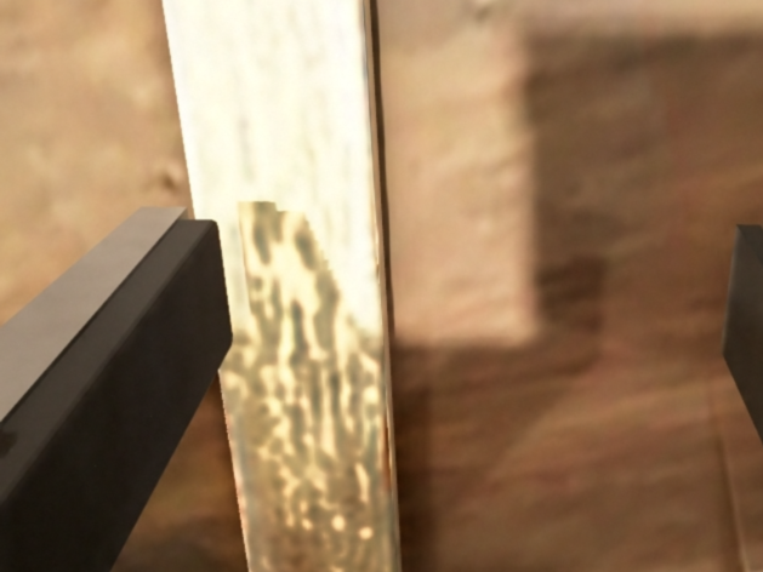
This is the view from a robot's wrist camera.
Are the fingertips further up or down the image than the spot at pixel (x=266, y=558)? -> up
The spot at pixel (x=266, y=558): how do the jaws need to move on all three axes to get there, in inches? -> left by 1.1 in, down by 2.0 in, forward by 0.9 in
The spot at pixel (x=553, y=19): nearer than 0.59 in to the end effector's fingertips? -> no
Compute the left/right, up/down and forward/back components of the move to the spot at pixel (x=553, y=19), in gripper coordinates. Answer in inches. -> right by 0.3 in, up by 0.7 in, forward by 1.1 in
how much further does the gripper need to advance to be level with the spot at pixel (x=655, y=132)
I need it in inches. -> 1.1 in
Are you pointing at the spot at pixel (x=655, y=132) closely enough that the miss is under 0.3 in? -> no
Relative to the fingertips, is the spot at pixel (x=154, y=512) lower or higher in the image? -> lower
